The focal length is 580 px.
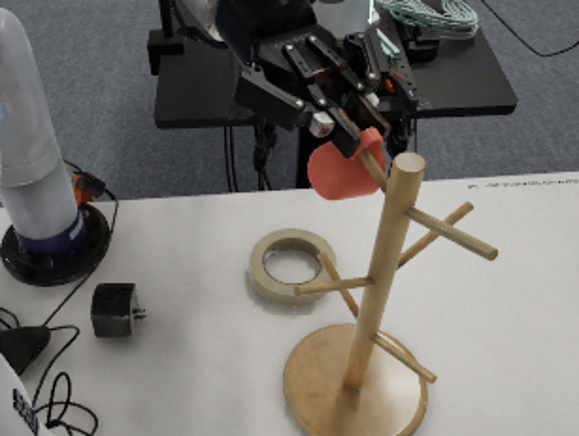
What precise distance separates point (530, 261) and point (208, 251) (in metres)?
0.432

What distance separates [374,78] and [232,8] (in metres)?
0.132

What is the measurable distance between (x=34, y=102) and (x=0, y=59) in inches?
2.44

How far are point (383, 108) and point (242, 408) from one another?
22.34 inches

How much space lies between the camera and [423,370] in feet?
1.733

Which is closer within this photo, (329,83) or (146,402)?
(329,83)

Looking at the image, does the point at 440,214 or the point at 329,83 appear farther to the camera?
the point at 440,214

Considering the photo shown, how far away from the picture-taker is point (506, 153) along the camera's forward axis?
6.899ft

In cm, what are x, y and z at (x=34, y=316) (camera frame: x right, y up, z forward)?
(-34.4, -13.2, 73.6)

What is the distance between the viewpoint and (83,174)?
87.6cm

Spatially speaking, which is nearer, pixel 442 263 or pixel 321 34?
pixel 321 34

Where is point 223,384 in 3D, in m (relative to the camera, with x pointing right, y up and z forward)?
(-0.081, -0.201, 0.682)

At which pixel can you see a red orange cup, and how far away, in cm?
(357, 182), 48.9 cm

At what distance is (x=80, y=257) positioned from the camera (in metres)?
0.782

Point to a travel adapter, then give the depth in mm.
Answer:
(114, 299), 700 mm

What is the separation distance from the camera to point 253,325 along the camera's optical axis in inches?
29.16

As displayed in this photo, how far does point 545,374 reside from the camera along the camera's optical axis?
0.712 metres

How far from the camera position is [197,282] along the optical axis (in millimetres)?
785

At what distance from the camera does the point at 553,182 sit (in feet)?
3.062
